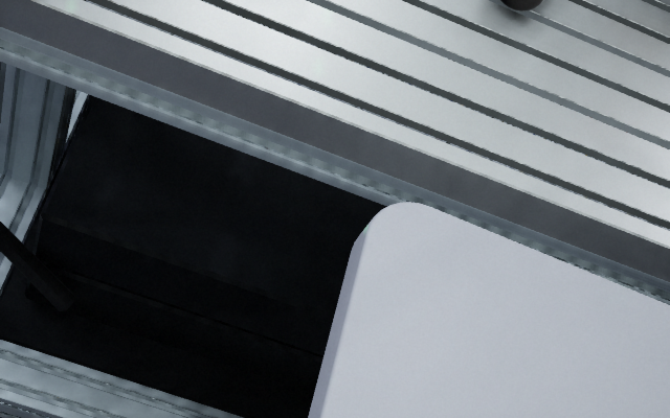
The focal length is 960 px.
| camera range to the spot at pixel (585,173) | 21.6 inches. |
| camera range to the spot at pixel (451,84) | 21.5 inches. |
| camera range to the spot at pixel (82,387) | 39.6 inches. |
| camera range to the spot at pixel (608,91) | 23.2 inches. |
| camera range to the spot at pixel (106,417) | 39.7 inches. |
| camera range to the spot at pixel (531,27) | 23.4 inches. |
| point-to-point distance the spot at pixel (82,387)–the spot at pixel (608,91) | 25.7 inches. |
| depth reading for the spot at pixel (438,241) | 19.6 inches. |
